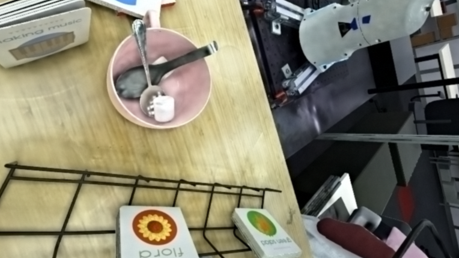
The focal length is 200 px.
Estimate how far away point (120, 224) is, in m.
0.245
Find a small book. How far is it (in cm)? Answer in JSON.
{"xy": [158, 230], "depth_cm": 26.0}
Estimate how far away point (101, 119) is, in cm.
27.9
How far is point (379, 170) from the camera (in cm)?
165.9
